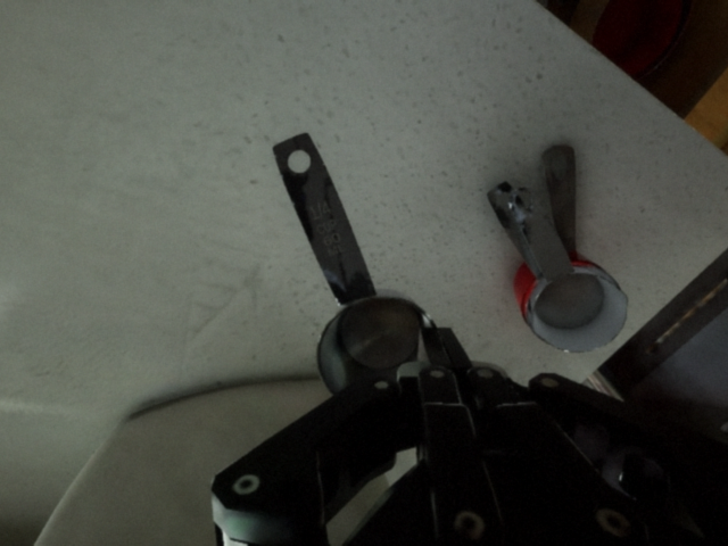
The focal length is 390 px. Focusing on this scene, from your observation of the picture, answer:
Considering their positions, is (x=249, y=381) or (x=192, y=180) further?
(x=249, y=381)

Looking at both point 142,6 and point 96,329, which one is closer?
point 142,6

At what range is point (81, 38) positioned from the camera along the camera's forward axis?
177 millimetres

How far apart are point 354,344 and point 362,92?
0.133 metres

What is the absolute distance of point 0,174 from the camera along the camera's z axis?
0.204 metres

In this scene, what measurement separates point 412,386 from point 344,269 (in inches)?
2.22

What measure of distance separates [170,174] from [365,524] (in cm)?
20.4

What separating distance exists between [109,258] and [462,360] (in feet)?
0.718

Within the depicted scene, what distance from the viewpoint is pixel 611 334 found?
0.814 ft

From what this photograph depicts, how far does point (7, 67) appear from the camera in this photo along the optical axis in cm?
17.9

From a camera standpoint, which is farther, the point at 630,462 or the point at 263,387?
the point at 263,387

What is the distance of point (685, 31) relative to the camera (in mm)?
328

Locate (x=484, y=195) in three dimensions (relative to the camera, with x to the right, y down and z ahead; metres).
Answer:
(0.080, -0.052, 0.253)

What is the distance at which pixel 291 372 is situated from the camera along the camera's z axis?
322 millimetres

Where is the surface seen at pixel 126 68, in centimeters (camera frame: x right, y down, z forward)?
(-11.1, -9.6, 18.5)

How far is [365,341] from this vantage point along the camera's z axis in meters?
0.198

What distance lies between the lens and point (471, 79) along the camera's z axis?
210mm
